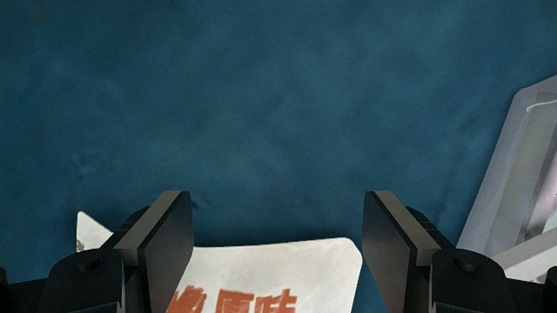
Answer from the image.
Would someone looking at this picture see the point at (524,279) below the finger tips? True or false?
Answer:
True.
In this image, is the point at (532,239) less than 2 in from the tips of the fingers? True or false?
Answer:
False.
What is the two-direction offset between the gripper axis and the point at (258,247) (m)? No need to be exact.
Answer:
You'd move 0.01 m left and 0.03 m down.
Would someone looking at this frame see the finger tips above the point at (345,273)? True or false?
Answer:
True.
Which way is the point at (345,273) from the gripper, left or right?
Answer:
Right for the point at (345,273).
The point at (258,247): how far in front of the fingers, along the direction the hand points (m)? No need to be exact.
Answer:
About 0.03 m along the axis.
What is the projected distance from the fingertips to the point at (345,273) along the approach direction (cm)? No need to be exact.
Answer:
3 cm along the approach axis.
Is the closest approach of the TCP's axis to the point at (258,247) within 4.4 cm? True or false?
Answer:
True.
